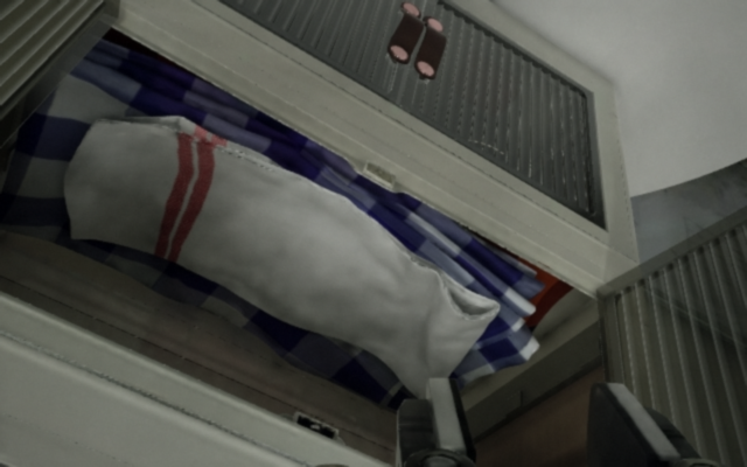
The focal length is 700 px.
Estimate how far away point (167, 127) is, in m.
0.44
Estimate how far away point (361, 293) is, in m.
0.54
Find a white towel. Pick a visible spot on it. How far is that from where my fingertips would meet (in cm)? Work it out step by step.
Where the fingertips would meet: pixel (516, 423), depth ~ 16.4 cm
White towel: pixel (186, 176), depth ~ 50.9 cm
Forward = object depth - fingertip depth = 50.9 - 16.4 = 34.5 cm
Right of the fingertips ~ -17.0 cm
Down from the fingertips ~ -8.6 cm
Total distance = sqrt(forward**2 + right**2 + down**2) = sqrt(34.5**2 + (-17.0)**2 + (-8.6)**2) = 39.4 cm
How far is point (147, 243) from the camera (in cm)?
55.8
